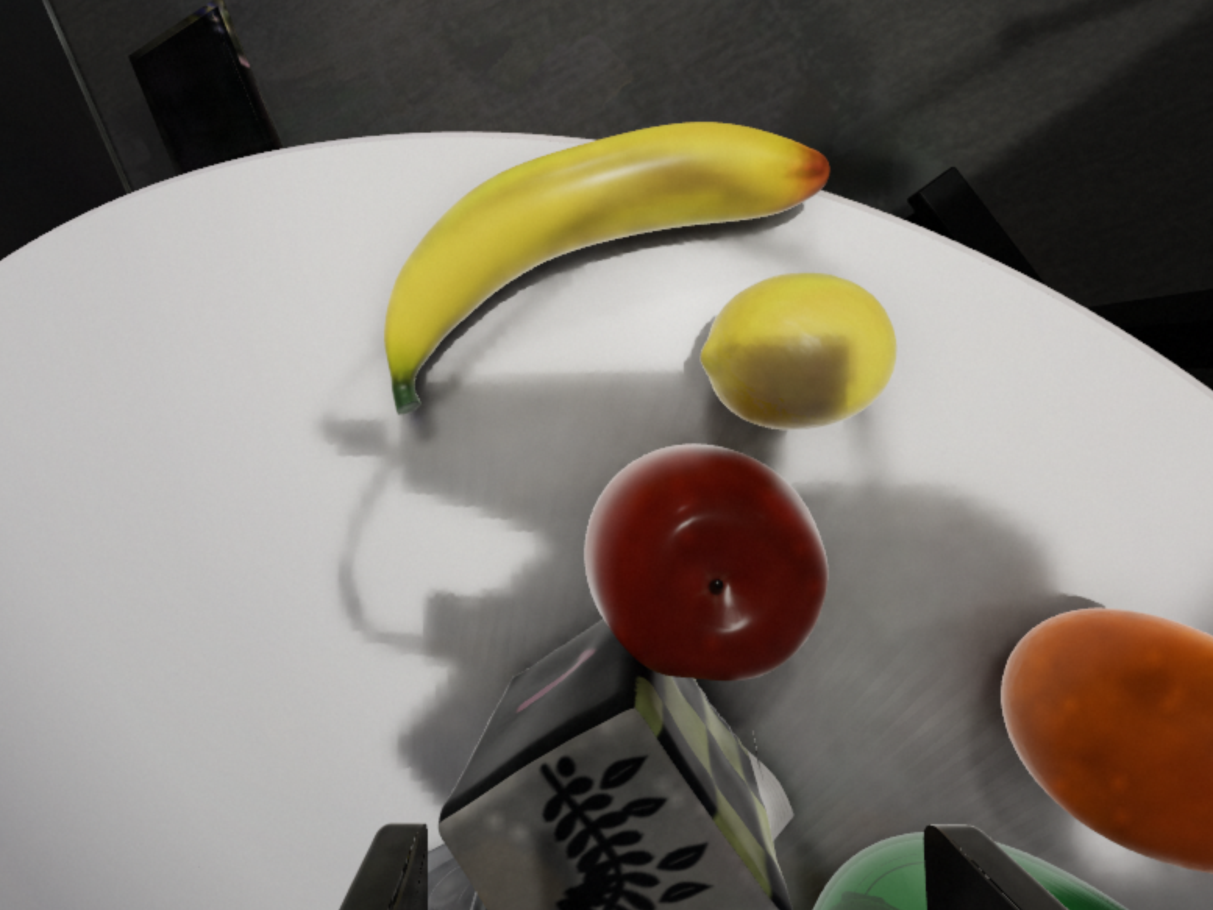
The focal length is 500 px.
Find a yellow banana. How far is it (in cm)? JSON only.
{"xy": [661, 167], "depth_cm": 16.5}
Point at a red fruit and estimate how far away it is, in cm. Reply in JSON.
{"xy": [734, 590], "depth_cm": 14.2}
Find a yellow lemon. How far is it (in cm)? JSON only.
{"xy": [826, 328], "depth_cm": 14.7}
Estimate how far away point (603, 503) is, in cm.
16.5
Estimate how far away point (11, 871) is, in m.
0.29
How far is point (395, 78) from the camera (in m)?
0.96
